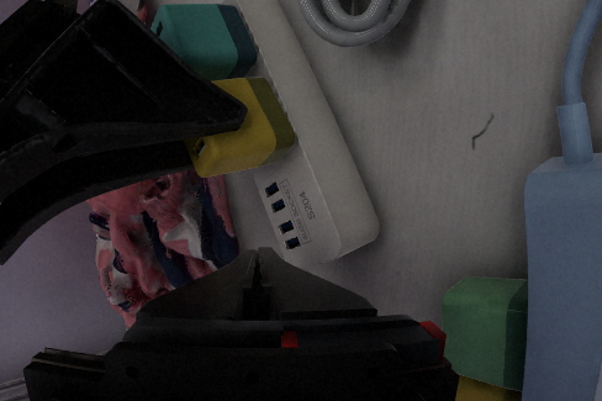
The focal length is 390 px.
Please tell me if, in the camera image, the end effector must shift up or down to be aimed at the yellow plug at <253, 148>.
up
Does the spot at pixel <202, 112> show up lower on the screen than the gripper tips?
no
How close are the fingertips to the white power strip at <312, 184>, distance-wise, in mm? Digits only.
57
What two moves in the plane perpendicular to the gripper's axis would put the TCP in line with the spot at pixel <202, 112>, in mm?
left by 24, up by 70
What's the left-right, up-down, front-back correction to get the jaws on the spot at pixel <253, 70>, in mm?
left by 3, up by 101, forward by 51
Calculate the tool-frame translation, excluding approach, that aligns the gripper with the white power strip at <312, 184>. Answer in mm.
right by 25, up by 40
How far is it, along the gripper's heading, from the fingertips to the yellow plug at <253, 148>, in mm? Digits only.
19
